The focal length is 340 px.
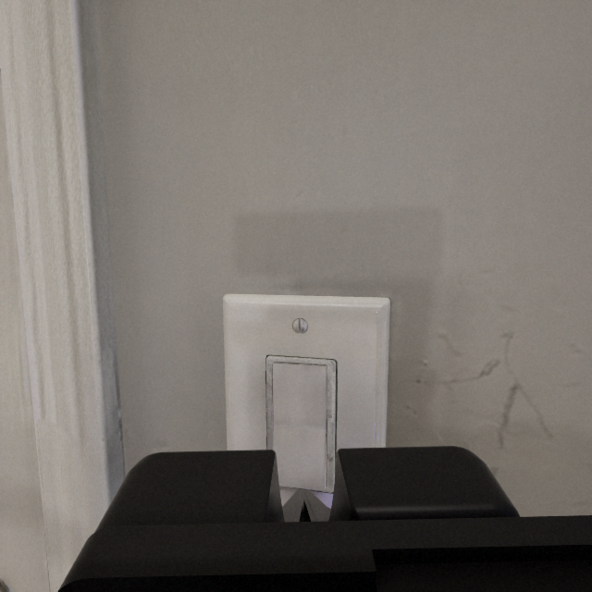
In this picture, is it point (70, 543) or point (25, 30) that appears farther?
point (70, 543)

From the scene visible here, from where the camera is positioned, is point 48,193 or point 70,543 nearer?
point 48,193

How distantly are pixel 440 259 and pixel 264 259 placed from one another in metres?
0.081

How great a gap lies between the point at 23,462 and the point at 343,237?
10.09 inches

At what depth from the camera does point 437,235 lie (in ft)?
0.481

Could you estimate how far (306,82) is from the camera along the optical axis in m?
0.151

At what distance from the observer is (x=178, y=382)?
0.183 m

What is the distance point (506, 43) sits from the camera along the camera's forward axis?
13.3 cm

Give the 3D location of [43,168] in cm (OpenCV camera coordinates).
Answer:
(-12.8, -6.4, 17.1)

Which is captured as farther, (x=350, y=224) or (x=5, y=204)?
(x=5, y=204)

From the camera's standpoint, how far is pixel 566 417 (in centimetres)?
14.4

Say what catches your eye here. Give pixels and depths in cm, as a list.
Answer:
- light switch rocker (294,450): 16.1 cm

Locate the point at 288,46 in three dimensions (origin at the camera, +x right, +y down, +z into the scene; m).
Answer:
(-0.004, -0.111, 0.151)

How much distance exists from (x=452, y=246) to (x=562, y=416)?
3.40 inches

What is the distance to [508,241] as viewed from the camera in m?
0.141

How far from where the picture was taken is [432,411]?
0.510 feet

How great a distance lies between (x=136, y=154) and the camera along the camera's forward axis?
0.174 metres

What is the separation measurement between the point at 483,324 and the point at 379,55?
0.405ft
